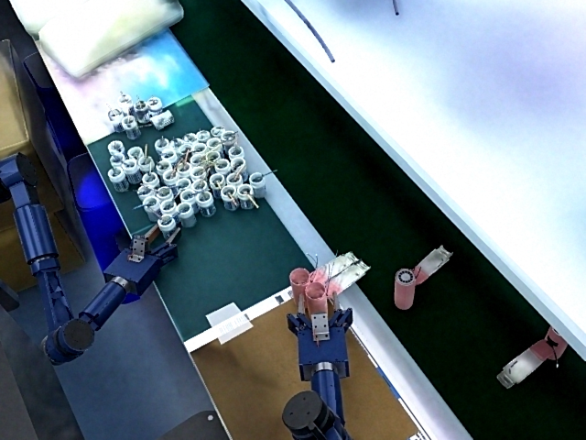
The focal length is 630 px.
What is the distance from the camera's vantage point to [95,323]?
46.44 inches

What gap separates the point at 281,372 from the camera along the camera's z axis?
3.880 feet

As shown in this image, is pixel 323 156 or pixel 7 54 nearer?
pixel 323 156

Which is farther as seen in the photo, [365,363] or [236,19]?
[236,19]

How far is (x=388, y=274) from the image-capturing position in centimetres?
130.5

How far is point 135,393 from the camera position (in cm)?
204.8

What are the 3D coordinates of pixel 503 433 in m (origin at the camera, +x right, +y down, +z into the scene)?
(0.363, 0.367, 1.084)

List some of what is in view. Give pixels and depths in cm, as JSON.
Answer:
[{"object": "white cushion", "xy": [103, 23], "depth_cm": 176.9}]

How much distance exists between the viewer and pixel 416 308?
1.249 metres

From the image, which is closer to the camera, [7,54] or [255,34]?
[255,34]

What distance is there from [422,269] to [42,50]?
4.445 feet

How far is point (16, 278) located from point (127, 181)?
1.019 metres

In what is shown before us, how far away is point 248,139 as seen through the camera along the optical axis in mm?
1592

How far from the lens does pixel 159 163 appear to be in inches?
57.72

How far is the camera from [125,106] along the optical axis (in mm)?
1637

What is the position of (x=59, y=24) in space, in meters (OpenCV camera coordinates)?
(-0.658, -0.550, 1.767)

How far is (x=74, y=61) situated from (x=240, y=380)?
1056mm

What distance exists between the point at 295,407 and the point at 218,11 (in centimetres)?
143.5
